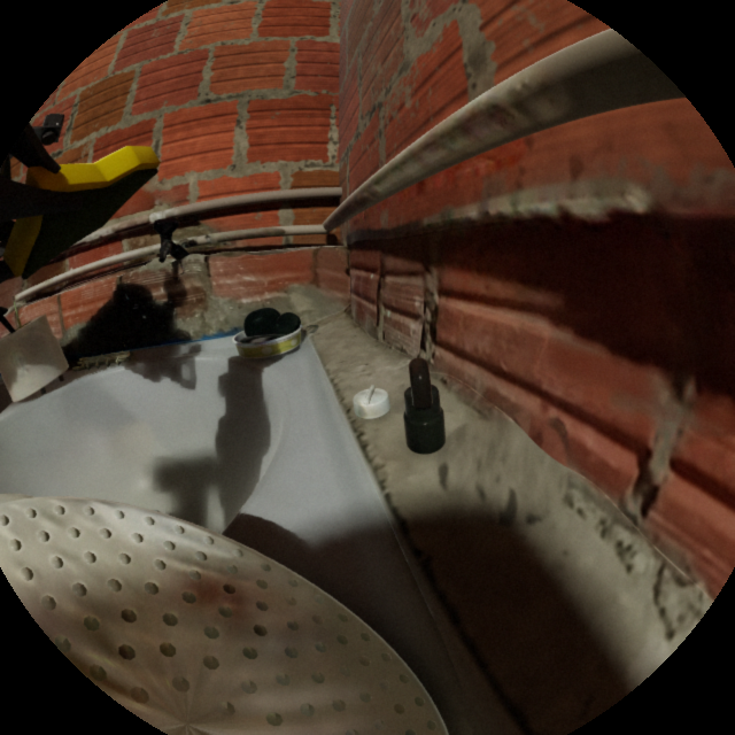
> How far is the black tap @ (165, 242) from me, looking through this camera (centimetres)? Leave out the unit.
37.1
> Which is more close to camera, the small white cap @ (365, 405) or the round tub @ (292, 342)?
small white cap
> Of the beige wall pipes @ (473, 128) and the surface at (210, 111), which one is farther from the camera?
surface at (210, 111)
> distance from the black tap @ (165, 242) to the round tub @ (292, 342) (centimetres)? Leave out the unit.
29.0
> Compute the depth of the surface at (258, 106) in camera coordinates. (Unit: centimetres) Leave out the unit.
41.1
